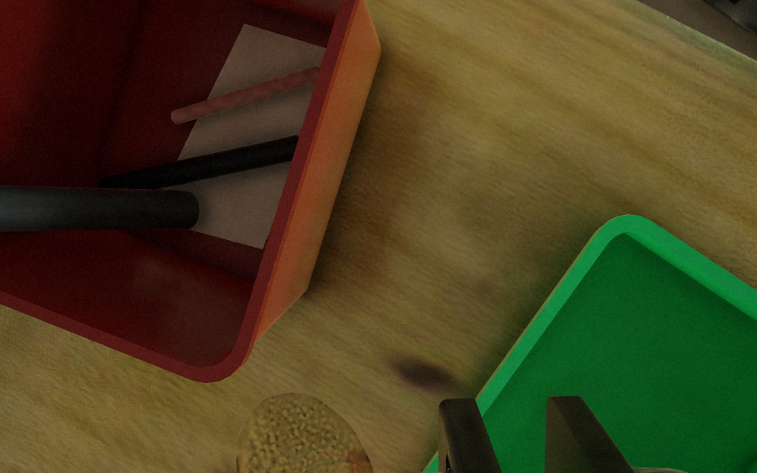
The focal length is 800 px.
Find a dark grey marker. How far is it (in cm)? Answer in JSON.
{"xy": [77, 216], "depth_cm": 28.5}
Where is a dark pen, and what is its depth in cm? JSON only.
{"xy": [225, 160], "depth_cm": 31.6}
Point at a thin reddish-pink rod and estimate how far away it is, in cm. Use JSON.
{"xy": [262, 89], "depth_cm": 31.6}
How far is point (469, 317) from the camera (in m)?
0.315
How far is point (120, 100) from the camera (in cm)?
33.8
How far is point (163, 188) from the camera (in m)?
0.335
